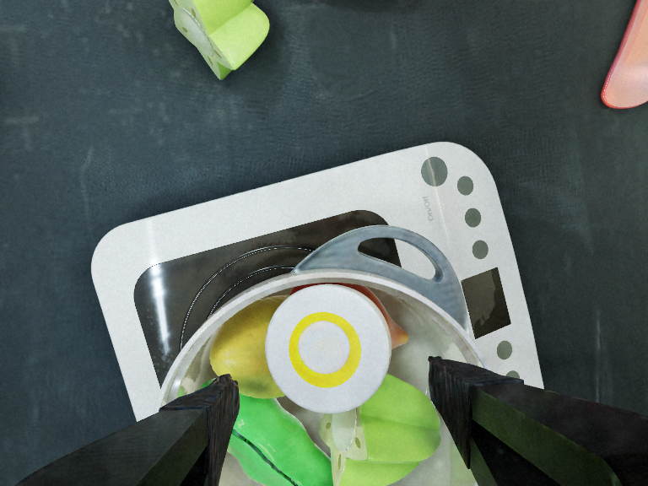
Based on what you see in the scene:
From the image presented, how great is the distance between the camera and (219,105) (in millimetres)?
240

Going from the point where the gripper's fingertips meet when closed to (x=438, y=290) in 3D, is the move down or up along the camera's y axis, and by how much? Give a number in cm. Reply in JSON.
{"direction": "up", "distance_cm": 2.4}

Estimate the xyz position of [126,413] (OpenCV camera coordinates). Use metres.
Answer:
(-0.099, 0.085, 0.249)

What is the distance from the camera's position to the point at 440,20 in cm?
24.3

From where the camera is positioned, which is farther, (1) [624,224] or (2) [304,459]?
(1) [624,224]

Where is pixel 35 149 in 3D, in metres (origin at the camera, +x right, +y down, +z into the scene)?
(-0.137, -0.044, 0.238)

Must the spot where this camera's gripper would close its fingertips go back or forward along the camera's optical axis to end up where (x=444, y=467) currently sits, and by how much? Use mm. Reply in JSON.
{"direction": "forward", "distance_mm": 48}

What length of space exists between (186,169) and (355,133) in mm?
84

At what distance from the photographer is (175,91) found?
0.784 ft

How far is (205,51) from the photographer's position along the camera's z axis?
222 mm

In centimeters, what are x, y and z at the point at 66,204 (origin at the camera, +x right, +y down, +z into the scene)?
(-12.4, -1.9, 24.0)

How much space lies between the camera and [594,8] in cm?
24.6

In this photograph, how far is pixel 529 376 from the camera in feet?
0.758

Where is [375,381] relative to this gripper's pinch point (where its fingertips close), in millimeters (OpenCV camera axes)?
(13, 2, 2)

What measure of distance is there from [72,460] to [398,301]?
0.472 ft

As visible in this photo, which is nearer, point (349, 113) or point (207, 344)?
point (207, 344)

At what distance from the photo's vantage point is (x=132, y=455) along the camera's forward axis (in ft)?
0.294

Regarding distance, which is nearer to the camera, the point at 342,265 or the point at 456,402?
the point at 456,402

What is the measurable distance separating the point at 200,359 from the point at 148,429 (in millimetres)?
95

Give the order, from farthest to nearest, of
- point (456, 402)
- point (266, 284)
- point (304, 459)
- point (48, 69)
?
point (48, 69) → point (304, 459) → point (266, 284) → point (456, 402)

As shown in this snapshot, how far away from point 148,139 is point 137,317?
0.086 meters

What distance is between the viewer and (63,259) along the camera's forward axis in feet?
0.794

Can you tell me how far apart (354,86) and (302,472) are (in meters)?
0.174

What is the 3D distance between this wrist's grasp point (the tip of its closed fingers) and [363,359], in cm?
1.1

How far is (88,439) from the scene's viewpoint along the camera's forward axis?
249 millimetres

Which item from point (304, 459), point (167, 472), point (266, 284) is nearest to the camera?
point (167, 472)

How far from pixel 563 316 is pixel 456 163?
106 mm
